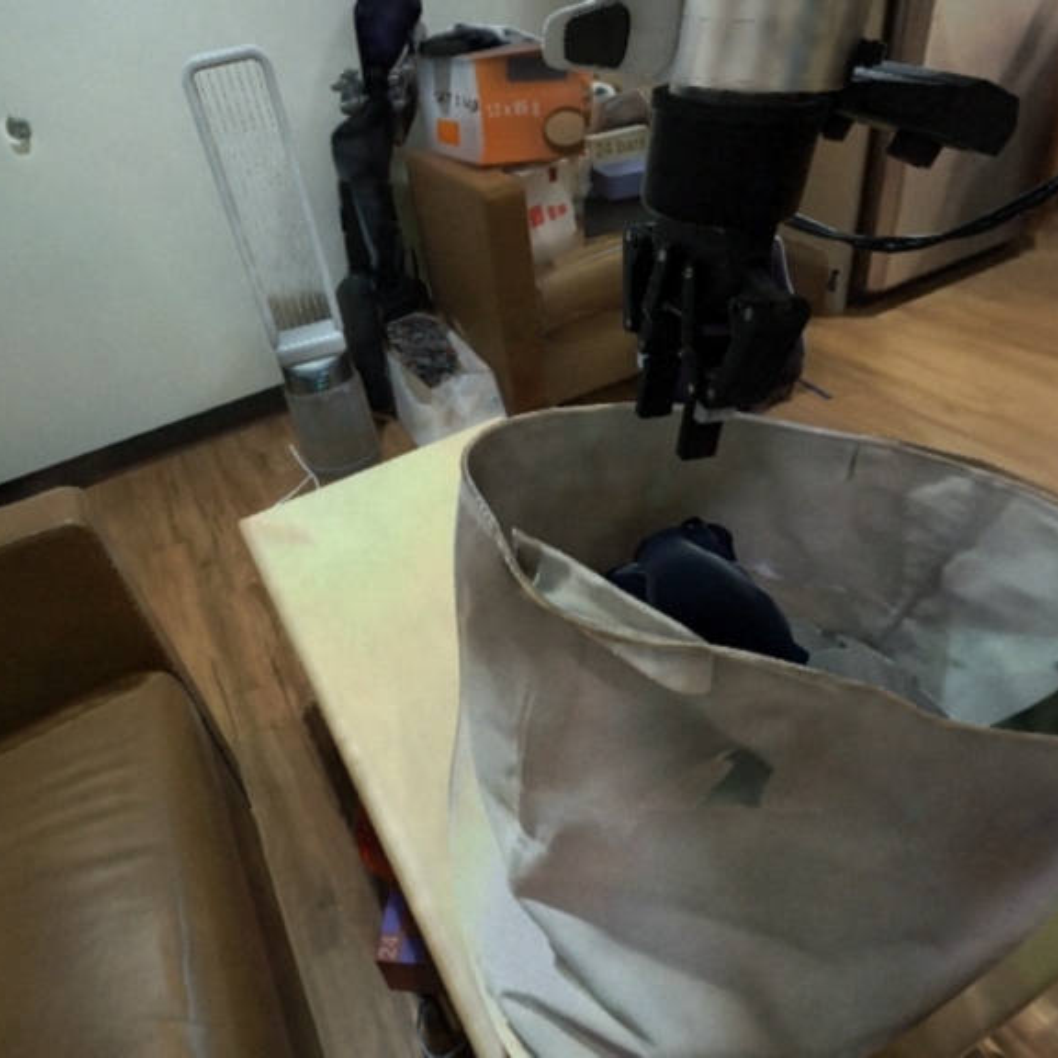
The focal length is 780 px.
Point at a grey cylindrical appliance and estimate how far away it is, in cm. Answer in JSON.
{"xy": [340, 432], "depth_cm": 208.8}
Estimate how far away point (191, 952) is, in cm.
72.1
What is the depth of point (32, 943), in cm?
73.4
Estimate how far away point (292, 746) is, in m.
1.47
